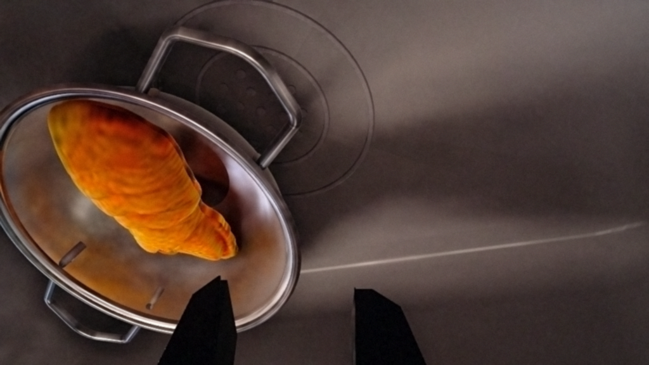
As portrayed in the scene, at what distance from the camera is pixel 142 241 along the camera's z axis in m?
0.164

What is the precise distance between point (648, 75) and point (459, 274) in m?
0.079

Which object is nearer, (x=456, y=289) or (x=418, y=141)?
(x=418, y=141)

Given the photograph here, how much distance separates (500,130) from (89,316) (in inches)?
6.71

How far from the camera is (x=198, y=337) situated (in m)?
0.113

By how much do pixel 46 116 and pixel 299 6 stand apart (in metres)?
0.077

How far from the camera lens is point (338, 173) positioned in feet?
0.553

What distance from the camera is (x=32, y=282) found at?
20.3 cm

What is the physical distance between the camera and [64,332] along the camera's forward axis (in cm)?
21.0

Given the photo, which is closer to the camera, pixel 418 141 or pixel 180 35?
pixel 180 35

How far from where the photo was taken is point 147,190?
141 millimetres

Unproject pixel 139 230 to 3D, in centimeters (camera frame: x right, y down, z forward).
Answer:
(-5.3, 1.4, 15.8)

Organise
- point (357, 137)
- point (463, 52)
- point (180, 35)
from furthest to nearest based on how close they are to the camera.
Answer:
point (357, 137) → point (463, 52) → point (180, 35)

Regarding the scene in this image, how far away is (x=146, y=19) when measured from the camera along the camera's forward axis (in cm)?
15.0

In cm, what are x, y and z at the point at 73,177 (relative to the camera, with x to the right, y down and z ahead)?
(-6.4, -0.1, 14.1)

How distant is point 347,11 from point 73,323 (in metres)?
0.151

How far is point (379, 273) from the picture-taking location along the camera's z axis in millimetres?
188

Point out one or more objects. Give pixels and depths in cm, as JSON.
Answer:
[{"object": "orange-yellow toy", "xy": [105, 165], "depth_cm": 13.4}]
